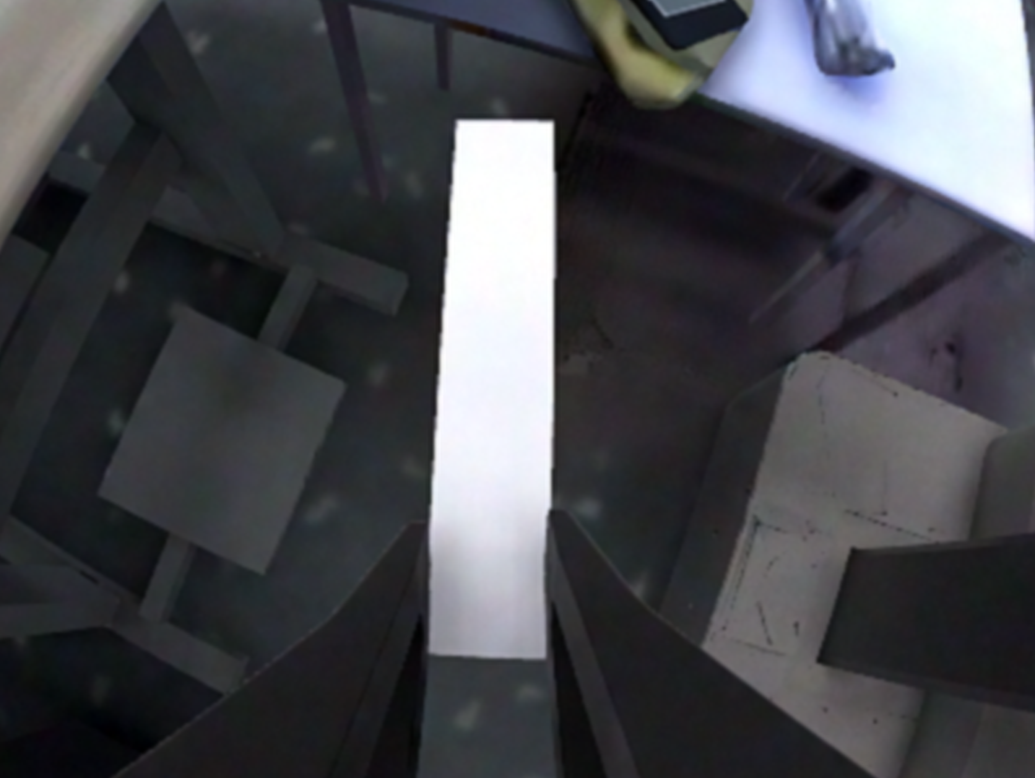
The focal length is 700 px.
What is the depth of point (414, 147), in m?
1.022
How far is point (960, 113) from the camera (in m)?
0.465
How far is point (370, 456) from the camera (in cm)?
87.6
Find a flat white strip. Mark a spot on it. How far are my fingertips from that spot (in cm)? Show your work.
Where the fingertips would meet: at (487, 543), depth ≈ 11.0 cm
Flat white strip: at (466, 589), depth ≈ 10.9 cm
Ahead = object depth - fingertip depth = 10.9 - 11.0 = -0.1 cm
Right of the fingertips ≈ -0.3 cm
Down from the fingertips ≈ 0.8 cm
Straight-line distance = sqrt(ahead^2 + right^2 + down^2) = sqrt((-0.1)^2 + (-0.3)^2 + 0.8^2) = 0.9 cm
